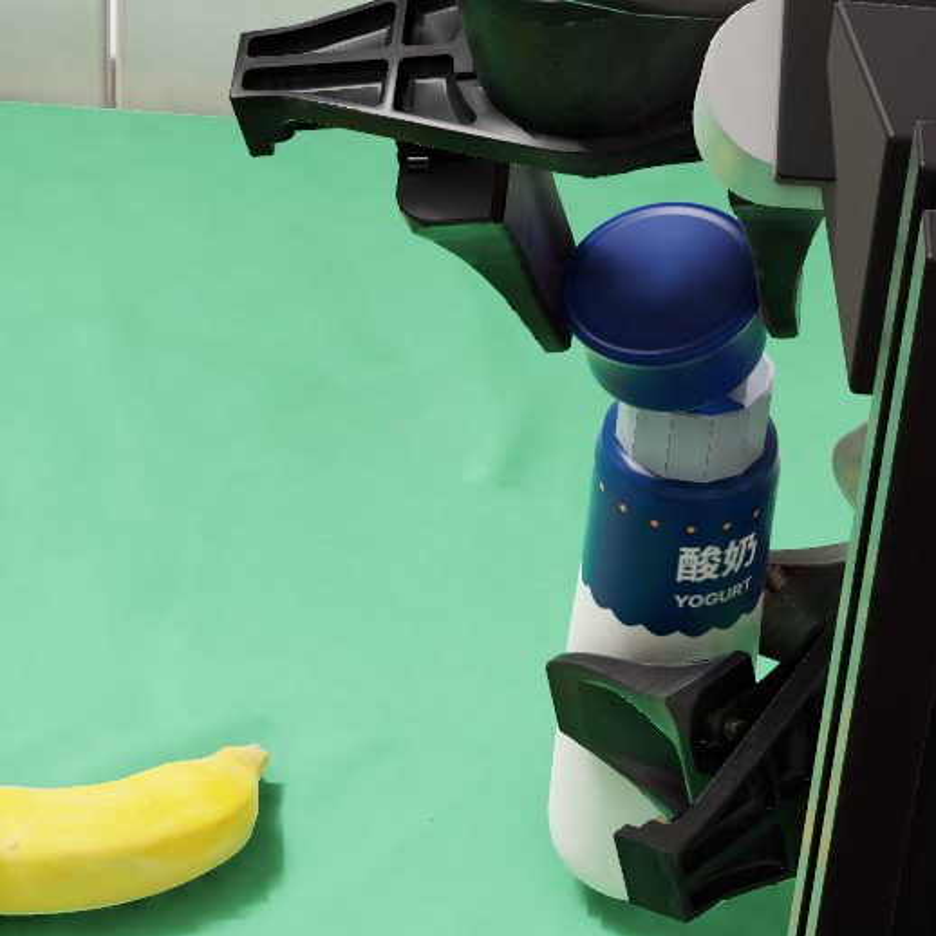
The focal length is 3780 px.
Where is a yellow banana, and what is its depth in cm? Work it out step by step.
Location: (98, 835)
Edge pixels: (125, 779), (145, 896)
Size in pixels = √((145 - 125)² + (896 - 779)²) = 119 px
Real size ≈ 3.2 cm
Depth = focal length · real size / size in pixels = 3780 · 3.2 / 119 = 101.6 cm
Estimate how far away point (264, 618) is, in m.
1.097
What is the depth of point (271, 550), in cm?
112.1
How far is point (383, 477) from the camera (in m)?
1.152
